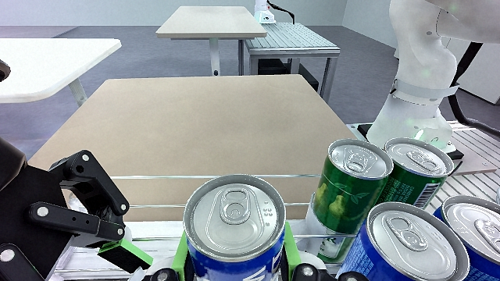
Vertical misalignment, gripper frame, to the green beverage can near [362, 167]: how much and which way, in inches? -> up: 1.1 inches
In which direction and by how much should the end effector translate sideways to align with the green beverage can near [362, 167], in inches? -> right: 4.0 inches
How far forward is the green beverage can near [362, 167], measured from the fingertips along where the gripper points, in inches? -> about 1.6 inches
